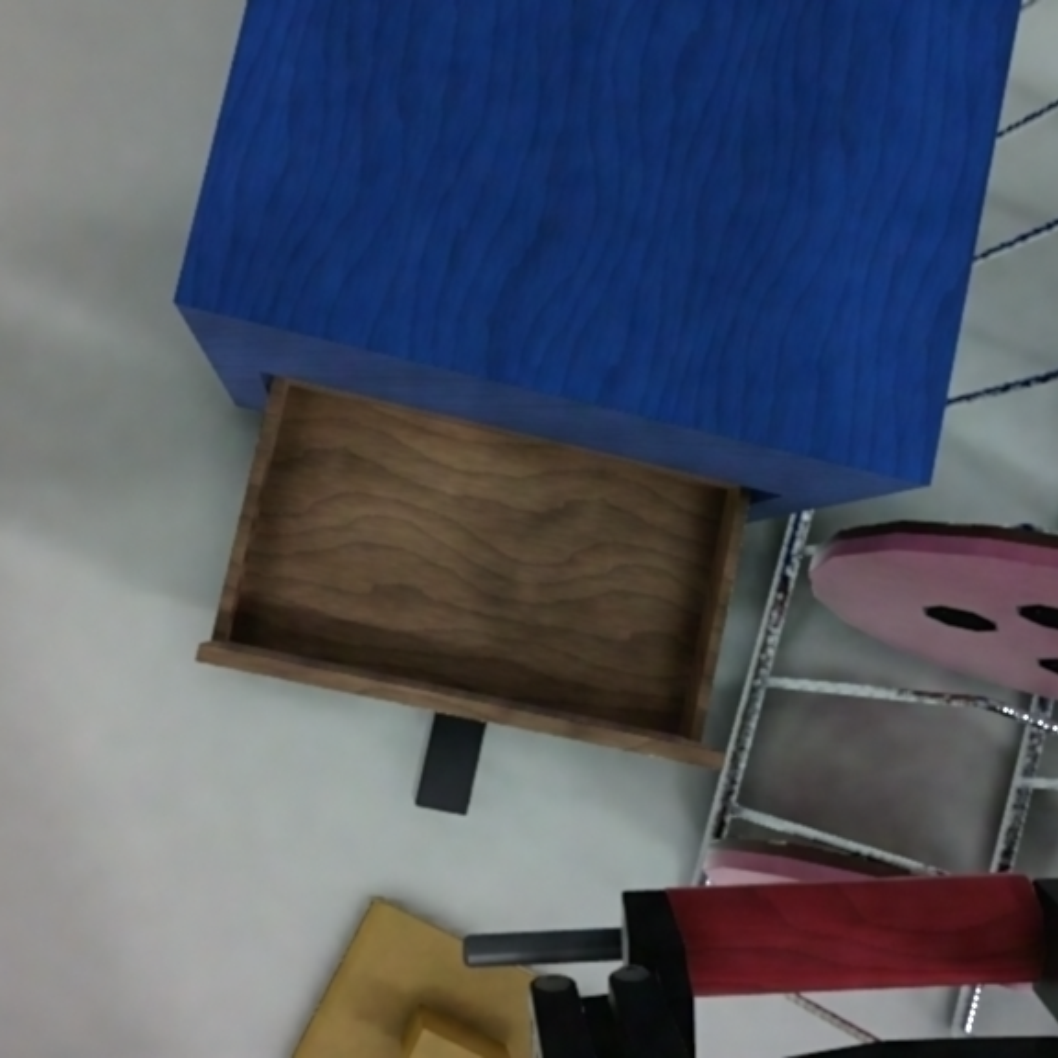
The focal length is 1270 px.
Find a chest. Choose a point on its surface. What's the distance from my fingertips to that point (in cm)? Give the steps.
Where the fingertips would meet: pixel (852, 948), depth ≈ 18.4 cm
Chest: pixel (630, 335), depth ≈ 22.8 cm
Forward = object depth - fingertip depth = 22.8 - 18.4 = 4.4 cm
Right of the fingertips ≈ -2.9 cm
Down from the fingertips ≈ -9.6 cm
Straight-line distance = √(forward² + right² + down²) = √(4.4² + (-2.9)² + (-9.6)²) = 11.0 cm
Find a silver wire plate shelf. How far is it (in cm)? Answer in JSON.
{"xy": [763, 669], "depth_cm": 34.2}
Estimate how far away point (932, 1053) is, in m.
0.131
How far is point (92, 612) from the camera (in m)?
0.324
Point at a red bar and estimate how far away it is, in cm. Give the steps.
Position in the image: (990, 917)
Opposite edges: (854, 878), (859, 989)
Apparent span = √((859 - 854)² + (989 - 878)²) = 111 px
Actual span ≈ 1.6 cm
Distance = focal length × actual span / apparent span = 1270 × 1.6 / 111 = 18.3 cm
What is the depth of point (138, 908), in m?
0.321
